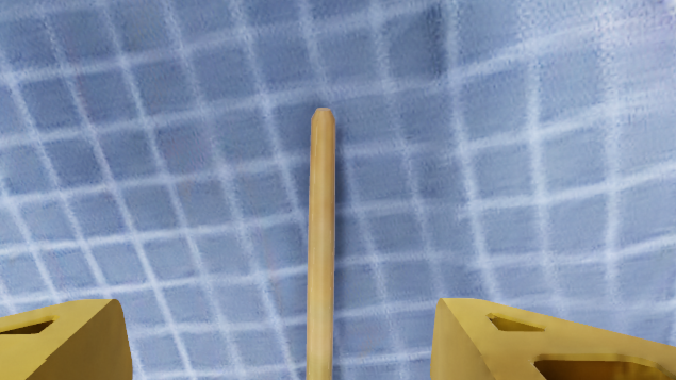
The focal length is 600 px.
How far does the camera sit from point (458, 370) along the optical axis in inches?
2.55

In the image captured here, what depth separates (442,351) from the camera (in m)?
0.07

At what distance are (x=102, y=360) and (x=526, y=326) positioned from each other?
0.155ft

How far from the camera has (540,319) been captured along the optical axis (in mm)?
66

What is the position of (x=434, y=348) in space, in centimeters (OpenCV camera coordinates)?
(1.3, 2.1, 7.8)

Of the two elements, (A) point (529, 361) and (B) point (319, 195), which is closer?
(A) point (529, 361)

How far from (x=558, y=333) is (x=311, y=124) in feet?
0.24

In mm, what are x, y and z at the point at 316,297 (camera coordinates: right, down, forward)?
(-5, 24, 134)

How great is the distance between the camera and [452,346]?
67 millimetres

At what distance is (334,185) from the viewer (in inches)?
4.99

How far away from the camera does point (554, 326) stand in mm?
63

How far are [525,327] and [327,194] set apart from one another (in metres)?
0.07

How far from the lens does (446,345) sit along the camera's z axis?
2.79 inches

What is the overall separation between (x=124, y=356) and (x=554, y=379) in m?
0.05

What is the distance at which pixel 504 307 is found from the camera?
0.230ft

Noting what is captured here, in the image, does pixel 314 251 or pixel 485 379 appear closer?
pixel 485 379
